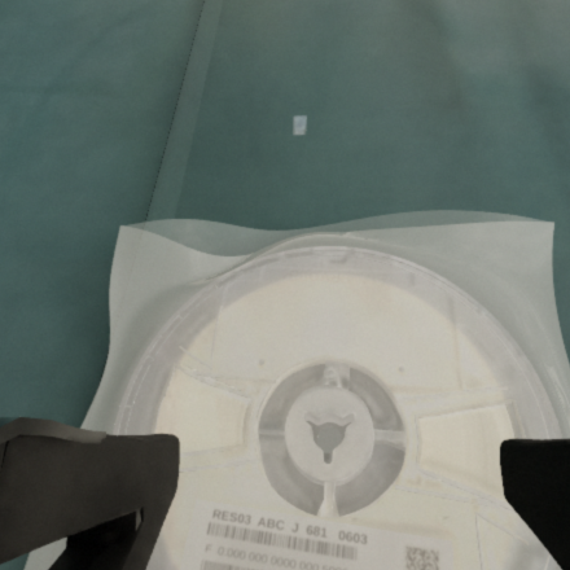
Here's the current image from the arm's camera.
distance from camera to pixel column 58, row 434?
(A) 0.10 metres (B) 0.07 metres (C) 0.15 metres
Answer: (B) 0.07 metres
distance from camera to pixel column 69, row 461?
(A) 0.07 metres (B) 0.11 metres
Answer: (A) 0.07 metres
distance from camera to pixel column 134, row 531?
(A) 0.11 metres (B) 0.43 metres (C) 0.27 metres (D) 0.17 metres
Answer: (A) 0.11 metres
